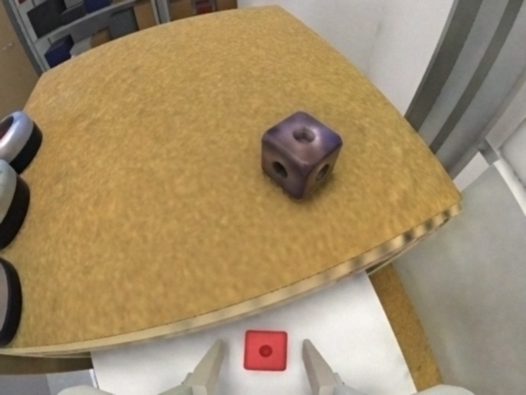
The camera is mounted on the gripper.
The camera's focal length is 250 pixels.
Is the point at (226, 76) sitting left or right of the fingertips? Left.
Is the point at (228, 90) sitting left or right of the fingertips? Left.
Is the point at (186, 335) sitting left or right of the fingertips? Left.
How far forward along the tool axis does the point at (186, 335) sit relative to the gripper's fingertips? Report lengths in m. 0.024 m.
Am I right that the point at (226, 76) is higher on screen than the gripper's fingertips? Yes.
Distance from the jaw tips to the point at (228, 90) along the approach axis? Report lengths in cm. 0.7 cm.
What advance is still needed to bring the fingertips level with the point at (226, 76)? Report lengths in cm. 1.8 cm.
